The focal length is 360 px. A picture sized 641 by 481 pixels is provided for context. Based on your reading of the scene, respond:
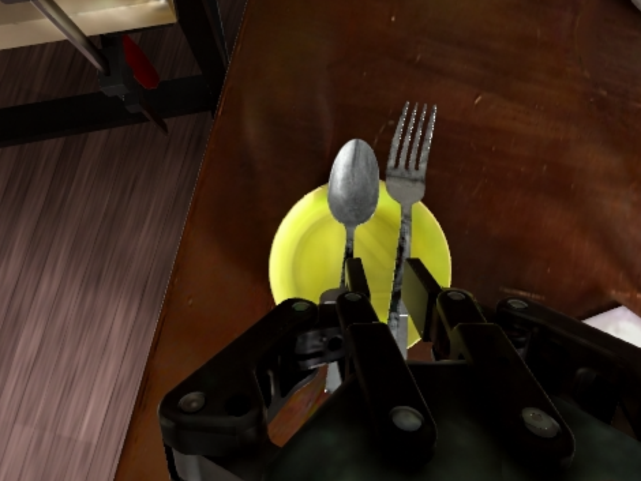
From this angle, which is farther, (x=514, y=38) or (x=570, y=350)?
(x=514, y=38)

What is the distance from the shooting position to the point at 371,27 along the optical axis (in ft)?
0.98

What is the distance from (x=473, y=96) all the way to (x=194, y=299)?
279 mm

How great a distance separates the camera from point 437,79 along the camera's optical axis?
299 mm

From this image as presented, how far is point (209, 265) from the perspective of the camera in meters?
0.28

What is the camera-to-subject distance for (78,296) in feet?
3.26

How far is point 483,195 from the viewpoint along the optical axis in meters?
0.29

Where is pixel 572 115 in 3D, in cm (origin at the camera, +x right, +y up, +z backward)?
(20.9, 10.5, -30.2)

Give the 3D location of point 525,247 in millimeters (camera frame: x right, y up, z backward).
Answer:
(164, -5, -291)

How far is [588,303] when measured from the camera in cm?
29.1

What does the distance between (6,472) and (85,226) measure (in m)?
0.68

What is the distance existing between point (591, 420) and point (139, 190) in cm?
113.0

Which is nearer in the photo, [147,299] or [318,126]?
[318,126]

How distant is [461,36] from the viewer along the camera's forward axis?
303mm

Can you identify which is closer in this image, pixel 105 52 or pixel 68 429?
pixel 105 52

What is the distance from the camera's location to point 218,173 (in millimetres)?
283

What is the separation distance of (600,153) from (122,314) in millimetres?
1089
